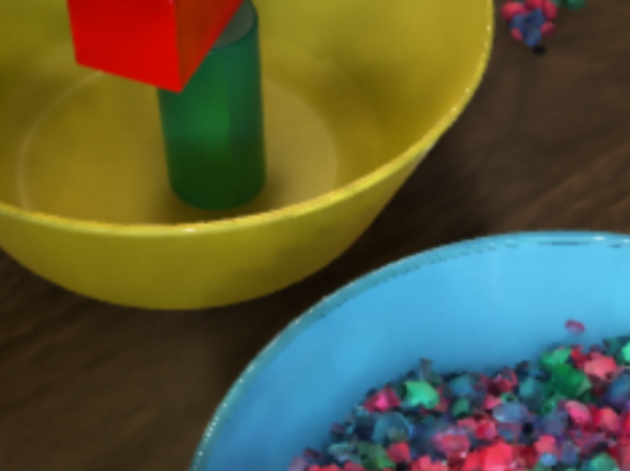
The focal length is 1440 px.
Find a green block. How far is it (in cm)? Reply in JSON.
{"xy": [203, 160], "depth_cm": 40.5}
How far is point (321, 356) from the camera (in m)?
0.326
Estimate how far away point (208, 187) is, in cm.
41.4
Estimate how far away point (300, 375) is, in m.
0.323
